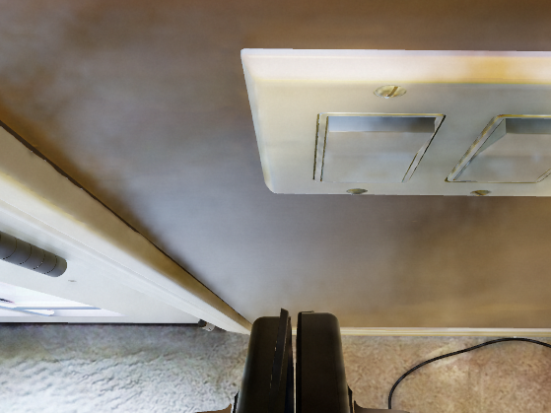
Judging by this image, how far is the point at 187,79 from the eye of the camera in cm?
17.6

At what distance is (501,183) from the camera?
0.244m

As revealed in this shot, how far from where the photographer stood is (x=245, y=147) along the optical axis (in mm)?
231

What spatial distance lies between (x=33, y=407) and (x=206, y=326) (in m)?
0.489

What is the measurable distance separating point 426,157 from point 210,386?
1218 millimetres

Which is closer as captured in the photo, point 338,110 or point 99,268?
point 338,110

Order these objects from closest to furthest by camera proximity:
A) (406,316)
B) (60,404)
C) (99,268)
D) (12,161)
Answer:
(12,161), (99,268), (406,316), (60,404)

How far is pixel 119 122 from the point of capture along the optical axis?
209mm

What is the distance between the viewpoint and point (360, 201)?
1.007 ft

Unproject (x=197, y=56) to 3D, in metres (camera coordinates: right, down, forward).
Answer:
(-0.018, -0.035, 0.163)

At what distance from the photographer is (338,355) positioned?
103 millimetres

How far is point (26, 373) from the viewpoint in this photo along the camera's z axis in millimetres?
1382

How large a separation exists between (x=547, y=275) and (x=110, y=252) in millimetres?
365

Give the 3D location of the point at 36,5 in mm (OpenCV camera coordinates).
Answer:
(-48, -40, 141)

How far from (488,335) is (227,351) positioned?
1.662ft

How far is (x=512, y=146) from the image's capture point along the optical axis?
196mm
